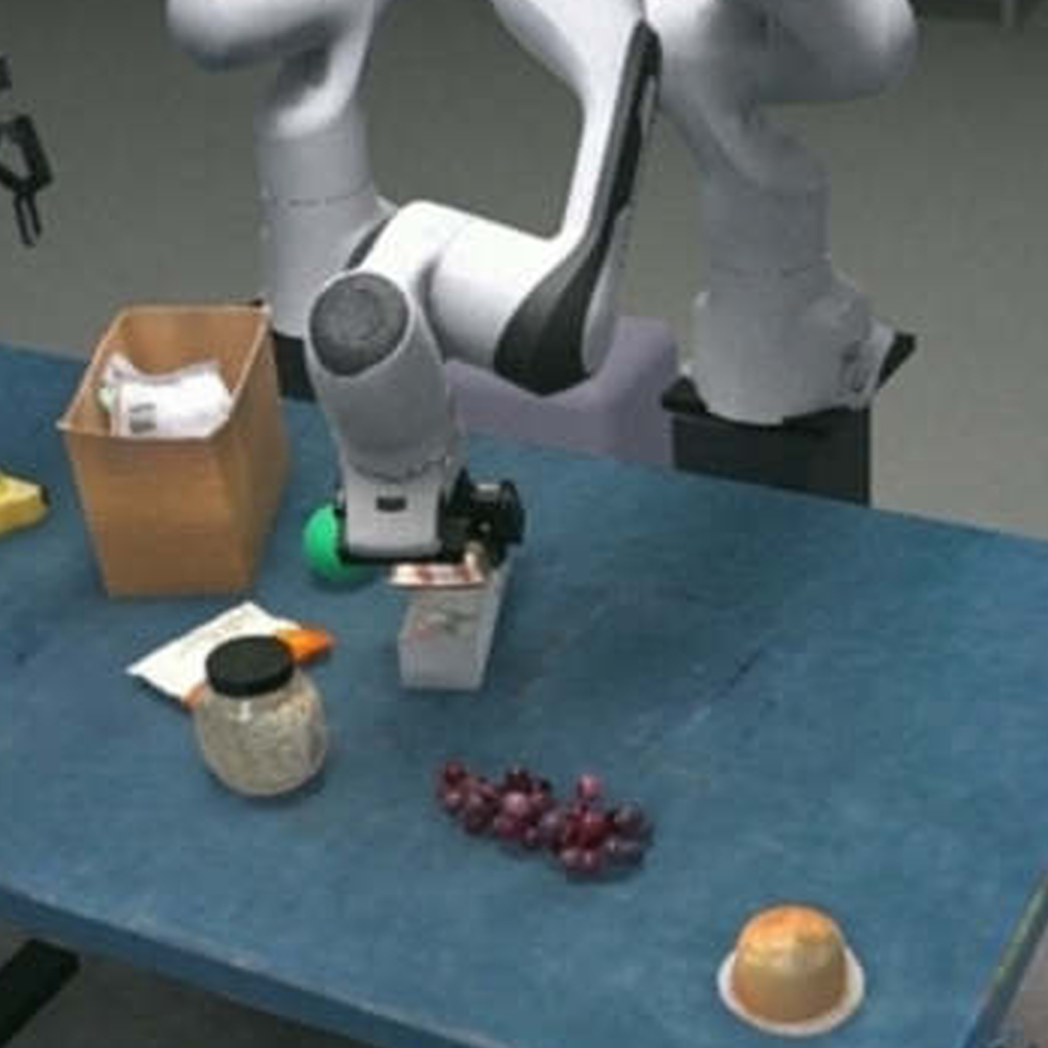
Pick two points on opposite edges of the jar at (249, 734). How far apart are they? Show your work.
True span ≈ 9.5 cm
Edge pixels: (199, 740), (324, 727)
Span in pixels = sqrt((324 - 199)^2 + (740 - 727)^2) = 126 px
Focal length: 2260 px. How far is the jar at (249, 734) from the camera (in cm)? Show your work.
Distance = focal length * true span / span in pixels = 2260 * 9.5 / 126 = 170.4 cm
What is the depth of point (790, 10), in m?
1.83
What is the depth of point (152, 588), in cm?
189.8
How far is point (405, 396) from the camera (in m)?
1.49
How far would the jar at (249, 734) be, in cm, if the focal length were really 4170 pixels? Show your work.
Distance = focal length * true span / span in pixels = 4170 * 9.5 / 126 = 314.4 cm
